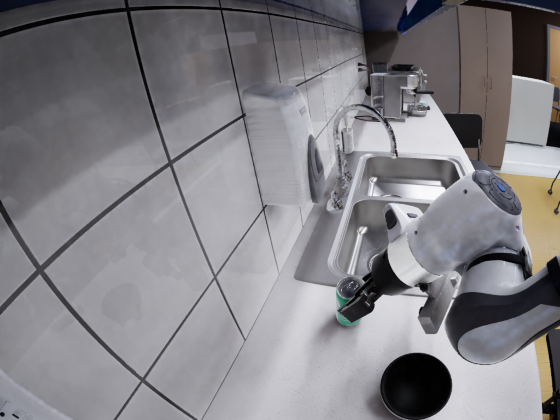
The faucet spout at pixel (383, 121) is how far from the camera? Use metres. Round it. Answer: About 0.69 metres
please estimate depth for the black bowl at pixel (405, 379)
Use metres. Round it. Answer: About 0.39 metres
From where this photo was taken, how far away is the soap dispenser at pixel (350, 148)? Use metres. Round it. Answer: About 1.25 metres
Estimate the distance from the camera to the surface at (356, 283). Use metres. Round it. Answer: About 0.50 metres
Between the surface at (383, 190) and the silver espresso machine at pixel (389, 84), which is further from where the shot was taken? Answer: The silver espresso machine at pixel (389, 84)
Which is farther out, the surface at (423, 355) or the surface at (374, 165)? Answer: The surface at (374, 165)
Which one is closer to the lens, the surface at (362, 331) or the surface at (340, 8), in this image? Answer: The surface at (362, 331)
